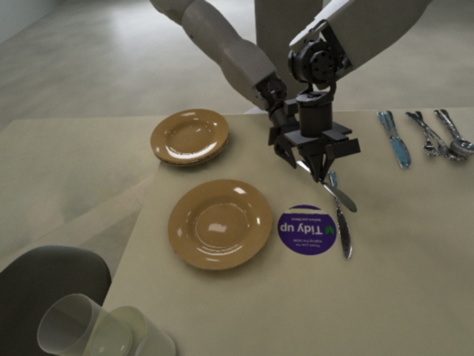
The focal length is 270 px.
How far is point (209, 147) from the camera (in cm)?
72.9
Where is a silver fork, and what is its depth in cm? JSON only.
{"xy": [409, 114], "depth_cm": 75.2}
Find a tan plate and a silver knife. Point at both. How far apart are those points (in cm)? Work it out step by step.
Tan plate: at (237, 225), depth ≈ 58.8 cm
Silver knife: at (339, 194), depth ≈ 47.8 cm
Offset across the image ≈ 19.5 cm
Depth offset = 58.8 - 47.8 = 11.0 cm
Distance = √(offset across the image² + depth offset²) = √(19.5² + 11.0²) = 22.4 cm
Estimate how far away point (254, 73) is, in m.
0.675
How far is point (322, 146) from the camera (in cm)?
47.8
